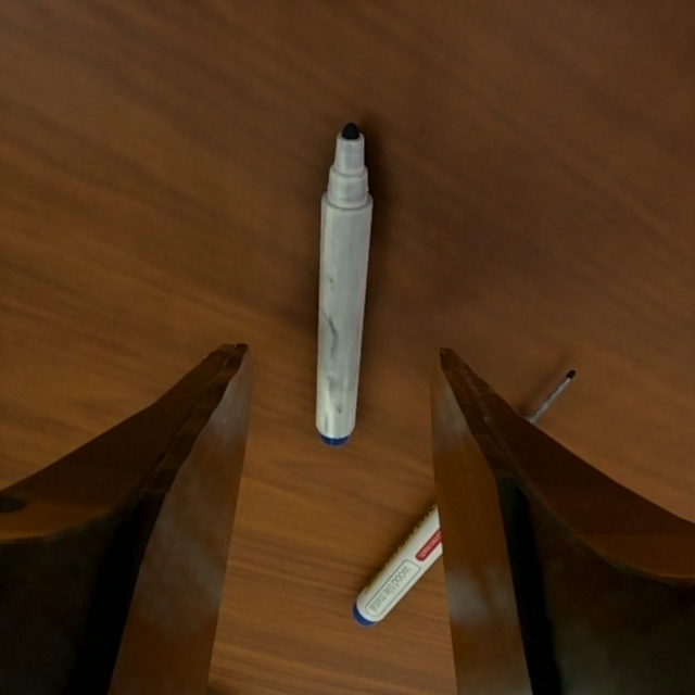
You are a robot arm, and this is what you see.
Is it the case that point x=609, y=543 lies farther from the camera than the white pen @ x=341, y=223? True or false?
False
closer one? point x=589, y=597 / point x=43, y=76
Point x=589, y=597
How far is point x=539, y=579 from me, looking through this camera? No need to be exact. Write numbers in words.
Eight centimetres
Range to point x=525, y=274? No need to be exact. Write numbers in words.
Fifteen centimetres
